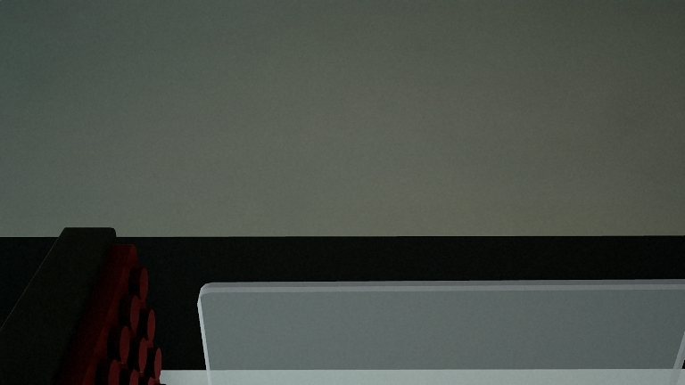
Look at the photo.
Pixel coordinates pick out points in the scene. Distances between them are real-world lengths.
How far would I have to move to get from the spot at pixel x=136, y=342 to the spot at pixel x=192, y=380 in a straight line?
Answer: 2.0 centimeters
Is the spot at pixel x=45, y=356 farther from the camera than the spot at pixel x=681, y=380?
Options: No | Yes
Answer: No
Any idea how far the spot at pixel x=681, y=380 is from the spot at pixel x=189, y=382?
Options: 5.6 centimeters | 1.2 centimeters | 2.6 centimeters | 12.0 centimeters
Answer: 5.6 centimeters
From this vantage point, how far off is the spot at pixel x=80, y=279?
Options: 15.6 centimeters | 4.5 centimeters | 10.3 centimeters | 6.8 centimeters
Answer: 6.8 centimeters
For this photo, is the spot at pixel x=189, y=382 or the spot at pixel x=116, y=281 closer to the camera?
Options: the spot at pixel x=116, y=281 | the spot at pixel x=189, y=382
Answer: the spot at pixel x=116, y=281
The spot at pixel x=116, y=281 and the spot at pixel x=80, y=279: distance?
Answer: 0.3 centimeters
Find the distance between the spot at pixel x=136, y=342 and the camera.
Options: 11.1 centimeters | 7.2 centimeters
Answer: 7.2 centimeters
